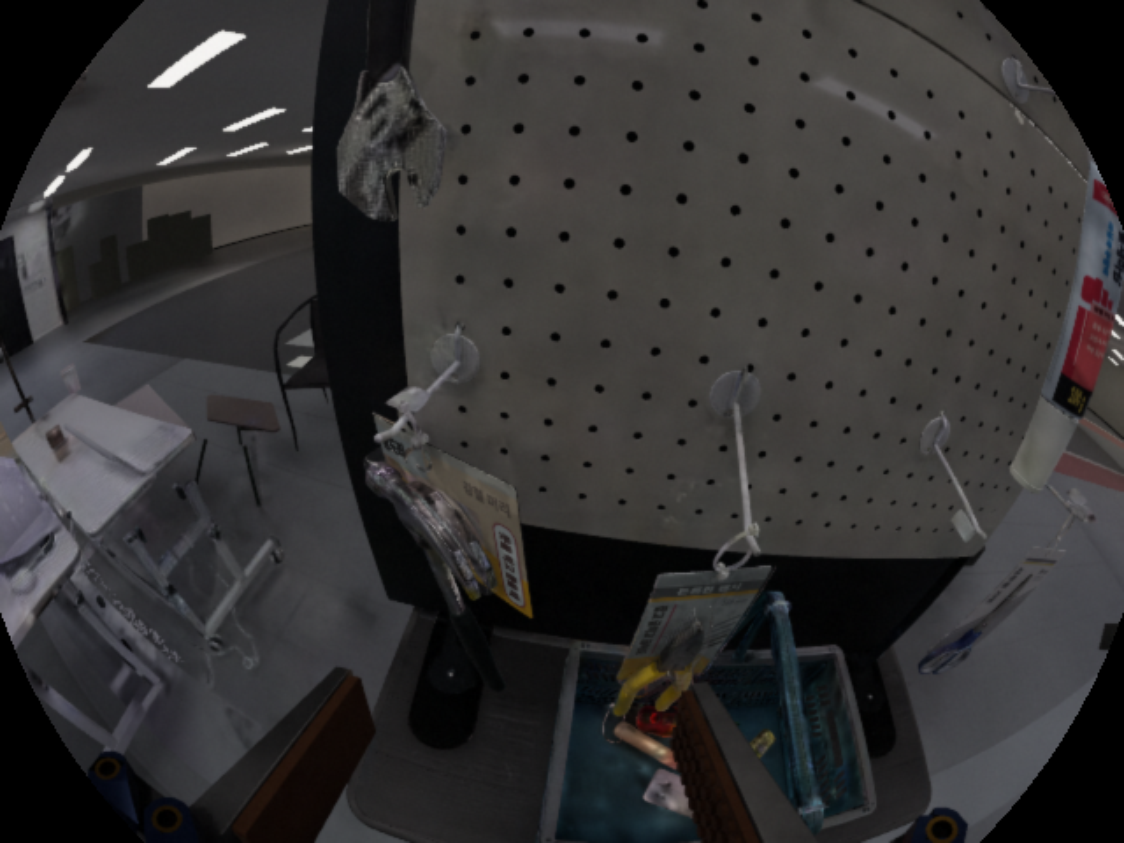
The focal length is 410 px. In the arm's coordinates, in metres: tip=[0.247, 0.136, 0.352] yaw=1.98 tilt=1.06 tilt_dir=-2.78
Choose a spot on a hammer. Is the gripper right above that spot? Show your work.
Hammer: pixel (441, 499)
Where the gripper would land: (520, 806)
Error right in the image ≈ -0.050 m
Error up in the image ≈ 0.116 m
Image right, in the arm's axes = (cos(yaw), sin(yaw)) = (cos(1.98), sin(1.98)) = (-0.398, 0.917)
Image up, in the arm's axes = (-sin(yaw), cos(yaw)) = (-0.917, -0.398)
Move = error right * image right + error up * image up = -0.050 * (-0.398, 0.917) + 0.116 * (-0.917, -0.398) = (-0.086, -0.092) m
New position = tip + move = (0.247, 0.136) + (-0.086, -0.092) = (0.161, 0.044) m
Distance to move = sqrt((-0.086)^2 + (-0.092)^2) = 0.126 m
Lined up (within 0.02 m)? 0.126 >= 0.02, so no
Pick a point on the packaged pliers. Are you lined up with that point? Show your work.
Packaged pliers: pixel (668, 622)
Where the gripper would land: (520, 806)
Error right in the image ≈ 0.084 m
Error up in the image ≈ 0.086 m
Image right, in the arm's axes = (cos(yaw), sin(yaw)) = (cos(1.98), sin(1.98)) = (-0.398, 0.917)
Image up, in the arm's axes = (-sin(yaw), cos(yaw)) = (-0.917, -0.398)
Move = error right * image right + error up * image up = 0.084 * (-0.398, 0.917) + 0.086 * (-0.917, -0.398) = (-0.112, 0.043) m
New position = tip + move = (0.247, 0.136) + (-0.112, 0.043) = (0.135, 0.179) m
Distance to move = sqrt((-0.112)^2 + 0.043^2) = 0.120 m
Lined up (within 0.02 m)? 0.120 >= 0.02, so no
